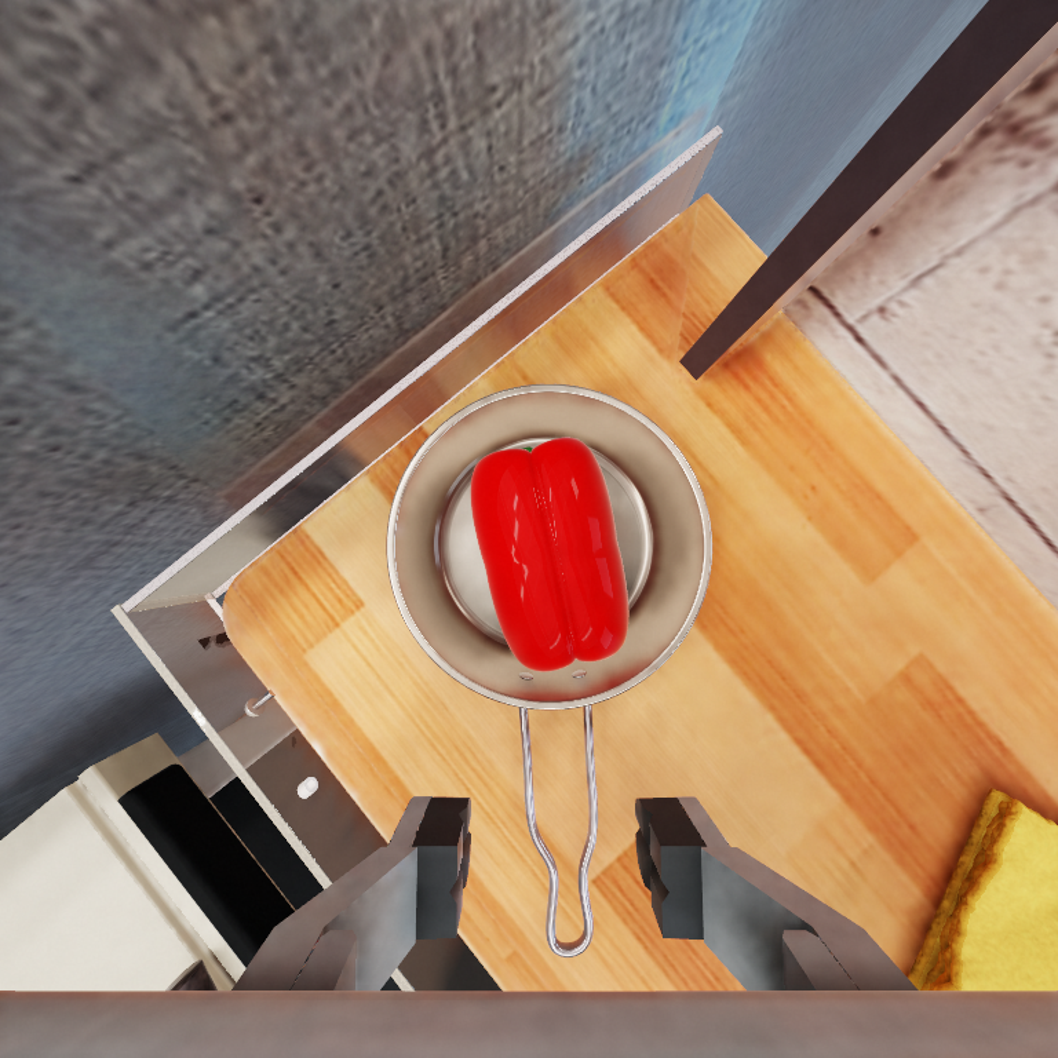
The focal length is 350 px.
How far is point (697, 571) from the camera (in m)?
0.109
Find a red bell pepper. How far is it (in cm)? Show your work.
Pixel: (564, 621)
Edges: (528, 446), (574, 662)
Apparent size = √((574 − 528)² + (662 − 446)²) = 221 px
True size ≈ 6.4 cm
Distance = focal length × true size / apparent size = 350 × 6.4 / 221 = 10.1 cm
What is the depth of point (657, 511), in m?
0.133
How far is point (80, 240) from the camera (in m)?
0.062
